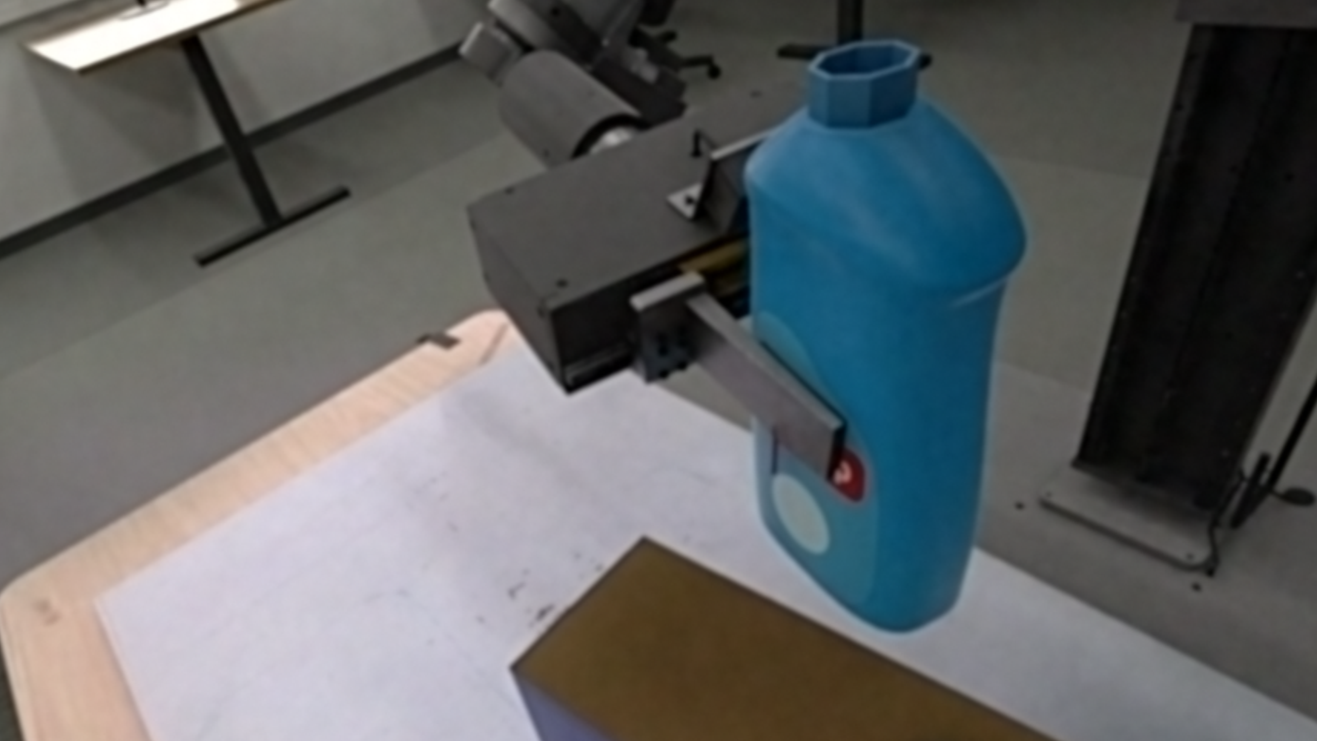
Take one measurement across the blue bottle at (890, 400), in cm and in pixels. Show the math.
True span ≈ 18.4 cm
Edge pixels: (880, 43), (898, 633)
Span in pixels = √((898 − 880)² + (633 − 43)²) = 590 px
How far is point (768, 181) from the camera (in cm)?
22.2
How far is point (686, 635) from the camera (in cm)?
33.8
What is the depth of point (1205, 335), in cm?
77.2
